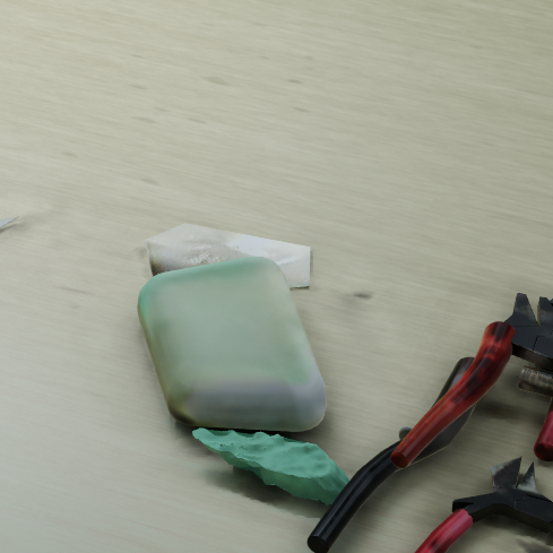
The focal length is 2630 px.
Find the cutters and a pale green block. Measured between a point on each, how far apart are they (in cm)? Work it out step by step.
Cutters: at (494, 346), depth ≈ 123.6 cm
Pale green block: at (251, 373), depth ≈ 122.5 cm
Offset in the image plane ≈ 11.6 cm
Depth offset = 123.6 − 122.5 = 1.1 cm
Straight-line distance = √(offset in the image plane² + depth offset²) = √(11.6² + 1.1²) = 11.7 cm
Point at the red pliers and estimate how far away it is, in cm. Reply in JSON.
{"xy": [501, 480], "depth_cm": 119.3}
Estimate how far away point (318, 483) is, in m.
1.19
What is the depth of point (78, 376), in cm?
127.2
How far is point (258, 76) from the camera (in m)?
1.45
